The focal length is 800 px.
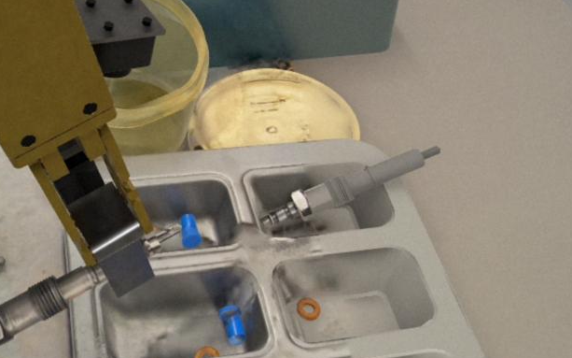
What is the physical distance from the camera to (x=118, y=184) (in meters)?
0.33

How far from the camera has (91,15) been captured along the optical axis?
29.6cm

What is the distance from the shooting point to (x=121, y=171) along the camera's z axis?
304mm

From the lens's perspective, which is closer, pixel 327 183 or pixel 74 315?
pixel 74 315

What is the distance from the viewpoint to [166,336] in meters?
0.50

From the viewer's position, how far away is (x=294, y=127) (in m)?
0.63

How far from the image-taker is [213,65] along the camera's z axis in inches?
27.17

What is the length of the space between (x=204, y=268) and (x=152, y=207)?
0.260ft

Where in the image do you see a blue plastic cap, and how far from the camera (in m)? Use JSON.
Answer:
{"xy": [235, 338], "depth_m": 0.495}

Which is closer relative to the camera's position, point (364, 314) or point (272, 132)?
point (364, 314)

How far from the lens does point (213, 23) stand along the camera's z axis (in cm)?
66.0

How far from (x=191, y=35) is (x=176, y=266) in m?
0.18

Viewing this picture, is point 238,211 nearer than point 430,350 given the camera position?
No

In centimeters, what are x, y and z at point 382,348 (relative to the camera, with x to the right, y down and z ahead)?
(5.7, 10.0, 47.4)

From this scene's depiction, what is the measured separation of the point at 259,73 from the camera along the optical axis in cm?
67.3

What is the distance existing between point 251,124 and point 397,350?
9.11 inches

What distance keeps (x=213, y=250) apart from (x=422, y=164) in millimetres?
159

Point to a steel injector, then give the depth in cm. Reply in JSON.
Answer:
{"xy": [32, 306], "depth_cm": 39.0}

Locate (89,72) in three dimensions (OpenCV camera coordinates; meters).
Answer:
(-0.064, -0.035, 0.257)
